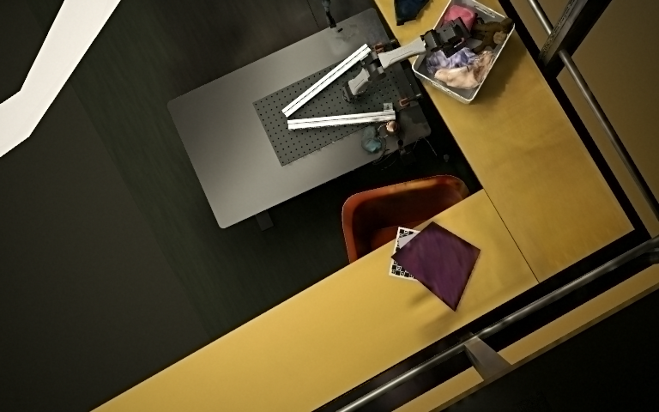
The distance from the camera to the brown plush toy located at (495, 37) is 14.5 ft.
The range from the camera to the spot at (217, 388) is 14.9 ft.
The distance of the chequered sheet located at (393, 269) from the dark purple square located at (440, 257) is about 0.7 ft.
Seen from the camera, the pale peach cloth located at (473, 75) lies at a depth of 14.6 ft.
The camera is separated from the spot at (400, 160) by 17.4 ft.
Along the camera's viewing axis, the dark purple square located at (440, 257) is 14.8 ft out.
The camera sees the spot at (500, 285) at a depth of 14.7 ft.
